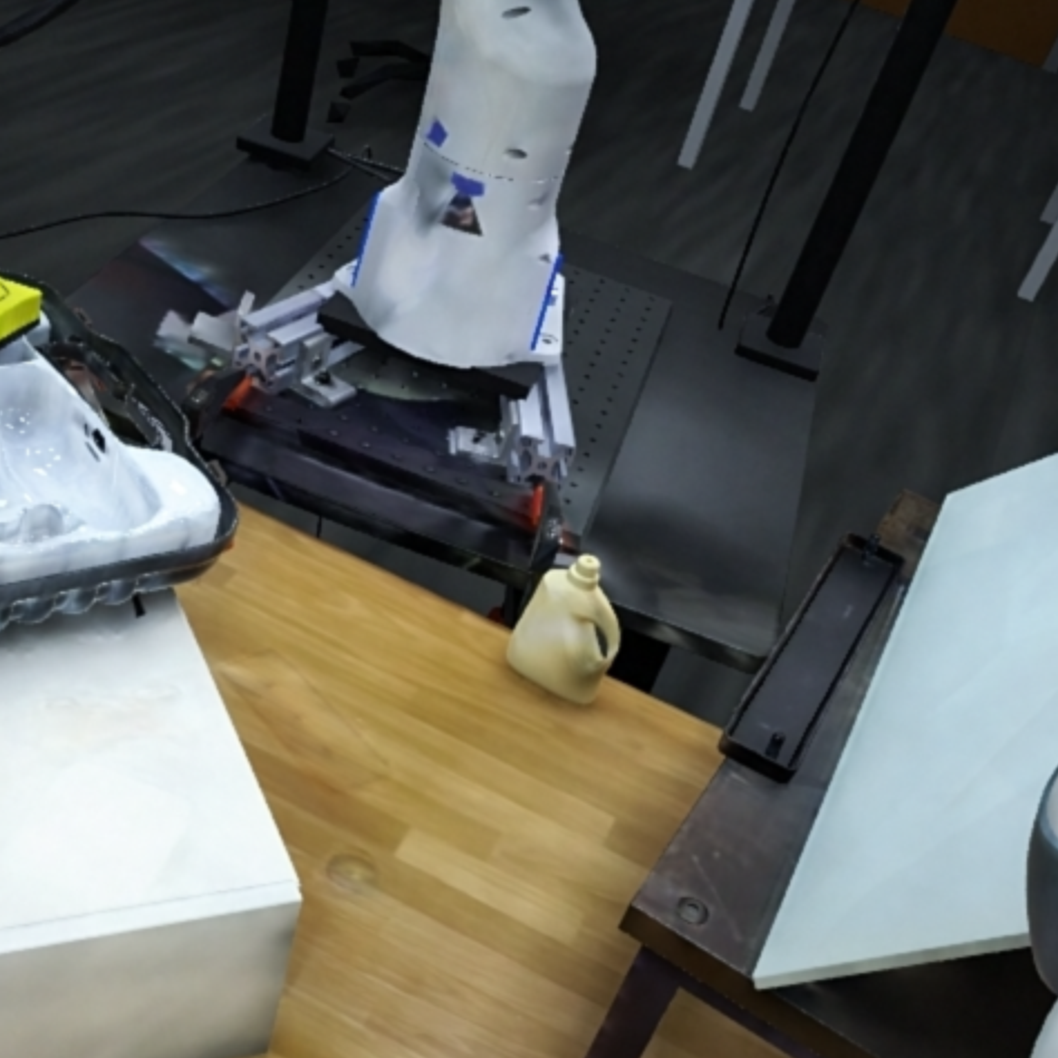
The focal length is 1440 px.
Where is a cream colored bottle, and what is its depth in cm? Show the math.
Location: (574, 659)
Endpoints: (525, 612), (613, 660)
Size in pixels = √((613 - 525)² + (660 - 612)²) = 100 px
True size ≈ 6.2 cm
Distance from the camera = focal length · true size / size in pixels = 1440 · 6.2 / 100 = 89.3 cm
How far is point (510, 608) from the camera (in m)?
1.061
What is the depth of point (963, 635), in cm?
63.2
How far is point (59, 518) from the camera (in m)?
0.672
